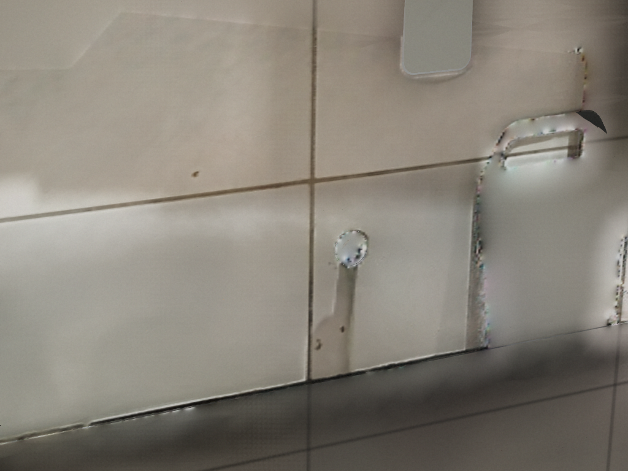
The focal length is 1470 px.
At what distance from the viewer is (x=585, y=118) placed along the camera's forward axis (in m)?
1.651

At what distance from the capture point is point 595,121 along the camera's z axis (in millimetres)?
1658

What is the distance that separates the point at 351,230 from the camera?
5.130 feet

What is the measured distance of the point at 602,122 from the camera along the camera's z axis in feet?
5.453

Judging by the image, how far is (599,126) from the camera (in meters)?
1.663

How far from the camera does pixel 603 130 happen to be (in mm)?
1667

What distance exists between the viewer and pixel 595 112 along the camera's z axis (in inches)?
65.07

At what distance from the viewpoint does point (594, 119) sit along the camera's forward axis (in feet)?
5.432
